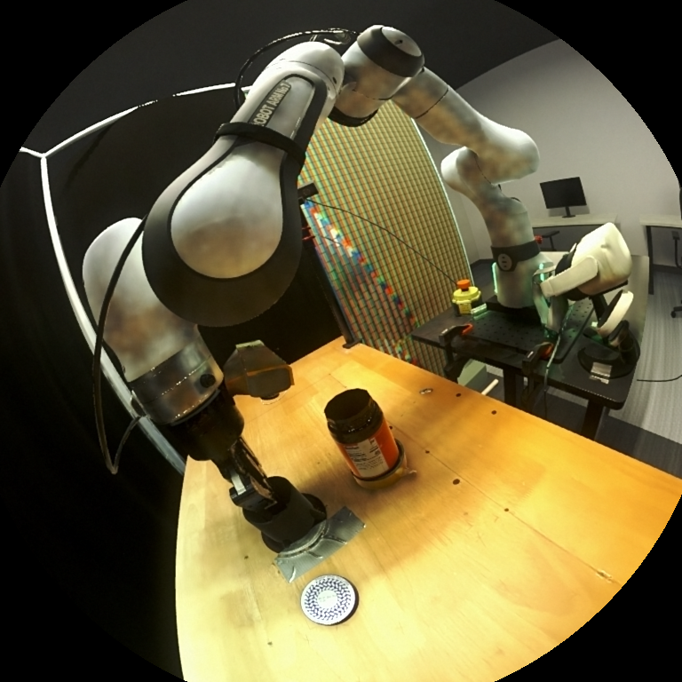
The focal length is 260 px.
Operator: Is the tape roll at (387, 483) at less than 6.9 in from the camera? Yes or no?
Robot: no
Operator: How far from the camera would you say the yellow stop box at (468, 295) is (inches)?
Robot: 26.1
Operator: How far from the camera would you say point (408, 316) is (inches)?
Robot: 51.9
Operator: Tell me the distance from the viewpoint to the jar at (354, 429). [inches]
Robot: 10.8
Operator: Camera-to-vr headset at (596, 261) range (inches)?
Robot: 9.0
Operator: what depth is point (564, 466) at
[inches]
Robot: 7.8
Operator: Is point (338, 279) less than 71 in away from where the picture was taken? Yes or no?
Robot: yes
